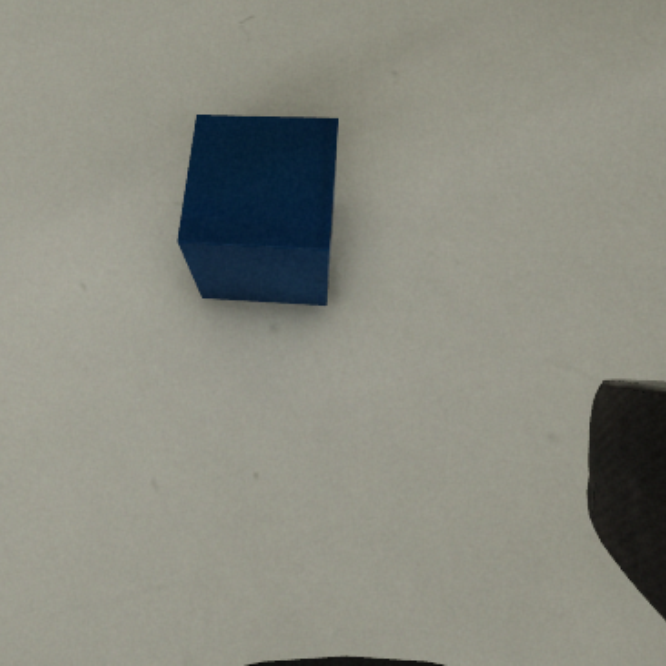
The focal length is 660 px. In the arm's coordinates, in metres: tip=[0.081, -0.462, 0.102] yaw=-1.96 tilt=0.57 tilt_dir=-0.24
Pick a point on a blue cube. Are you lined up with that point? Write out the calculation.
Blue cube: pixel (257, 215)
Spot straight below the gripper: (301, 510)
Gap right in the picture: about -0.011 m
Gap up in the picture: about 0.090 m
Picture right, in the arm's axes = (cos(yaw), sin(yaw)) = (cos(-1.96), sin(-1.96)) = (-0.379, -0.925)
Picture up, in the arm's axes = (-sin(yaw), cos(yaw)) = (0.925, -0.379)
Move = gap right * picture right + gap up * picture up = -0.011 * (-0.379, -0.925) + 0.090 * (0.925, -0.379) = (0.087, -0.024) m
New position = tip + move = (0.081, -0.462) + (0.087, -0.024) = (0.168, -0.486) m
Distance to move = sqrt(0.087^2 + (-0.024)^2) = 0.090 m
Lined up (within 0.02 m)? 0.090 >= 0.02, so no
